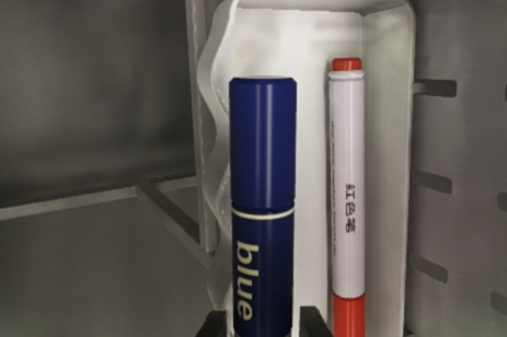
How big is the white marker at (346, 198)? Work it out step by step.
True size ≈ 11.0 cm
Edges: (346, 58), (346, 297)
Size in pixels = 297 - 58 = 239 px
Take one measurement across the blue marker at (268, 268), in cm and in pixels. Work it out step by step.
True size ≈ 1.5 cm
Edges: (232, 268), (293, 268)
Size in pixels = 293 - 232 = 61 px
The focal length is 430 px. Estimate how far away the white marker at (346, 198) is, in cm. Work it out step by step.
Depth = focal length * true size / size in pixels = 430 * 11.0 / 239 = 19.8 cm
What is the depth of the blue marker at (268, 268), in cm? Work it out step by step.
Depth = focal length * true size / size in pixels = 430 * 1.5 / 61 = 10.6 cm
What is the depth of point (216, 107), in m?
0.156
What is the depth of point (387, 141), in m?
0.197
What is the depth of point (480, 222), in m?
0.166
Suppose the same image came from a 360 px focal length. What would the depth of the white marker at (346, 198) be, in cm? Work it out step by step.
Depth = focal length * true size / size in pixels = 360 * 11.0 / 239 = 16.6 cm
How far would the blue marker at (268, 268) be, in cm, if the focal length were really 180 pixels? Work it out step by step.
Depth = focal length * true size / size in pixels = 180 * 1.5 / 61 = 4.4 cm
